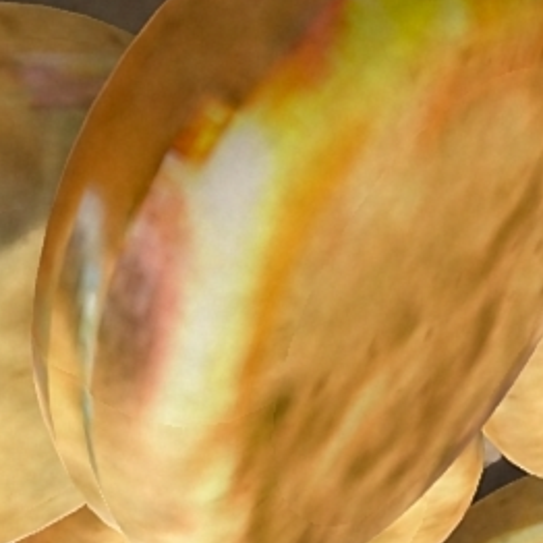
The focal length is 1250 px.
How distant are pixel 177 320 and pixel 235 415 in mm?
14

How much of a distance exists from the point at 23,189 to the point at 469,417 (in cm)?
7.9

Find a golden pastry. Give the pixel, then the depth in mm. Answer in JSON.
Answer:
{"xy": [403, 125], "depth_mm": 129}

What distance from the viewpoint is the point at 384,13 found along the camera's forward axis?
125mm

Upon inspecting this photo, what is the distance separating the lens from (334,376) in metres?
0.14

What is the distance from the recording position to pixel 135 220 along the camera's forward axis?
0.12 m

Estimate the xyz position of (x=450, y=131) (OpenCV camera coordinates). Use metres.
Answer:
(0.020, -0.015, 0.138)

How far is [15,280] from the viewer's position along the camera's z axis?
15.0 centimetres

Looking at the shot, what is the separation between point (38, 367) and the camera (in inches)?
5.53

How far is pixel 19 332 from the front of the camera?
157mm

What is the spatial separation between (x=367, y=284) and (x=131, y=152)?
3.2cm

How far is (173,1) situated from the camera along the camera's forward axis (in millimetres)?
130

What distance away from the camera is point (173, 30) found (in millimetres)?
127

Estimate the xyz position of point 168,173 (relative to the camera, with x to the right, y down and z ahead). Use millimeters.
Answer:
(-10, -10, 122)

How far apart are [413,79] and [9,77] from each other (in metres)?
0.04
